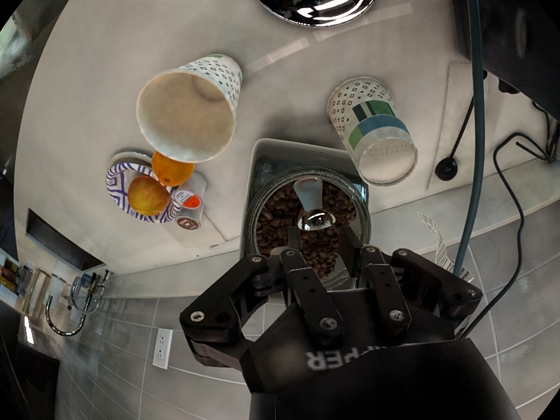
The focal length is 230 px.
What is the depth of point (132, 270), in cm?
74.0
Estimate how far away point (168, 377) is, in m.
0.420
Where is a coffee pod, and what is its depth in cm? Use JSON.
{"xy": [187, 191], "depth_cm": 32.4}
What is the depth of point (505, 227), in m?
0.266
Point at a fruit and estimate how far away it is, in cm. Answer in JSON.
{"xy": [140, 198], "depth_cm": 31.9}
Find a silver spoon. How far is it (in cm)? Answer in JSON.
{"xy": [308, 198], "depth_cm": 23.0}
